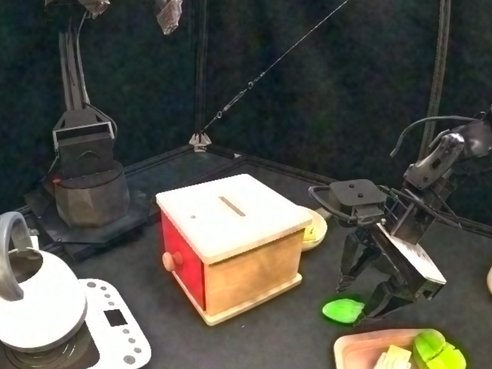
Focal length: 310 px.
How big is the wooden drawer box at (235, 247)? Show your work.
Physical size ≈ 17.4 cm
Edges: (164, 264), (304, 232)
Apparent size = √((304 - 164)² + (264 - 232)²) = 144 px
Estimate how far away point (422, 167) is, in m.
0.284
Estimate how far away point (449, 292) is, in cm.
36.4
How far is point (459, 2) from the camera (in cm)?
42.2
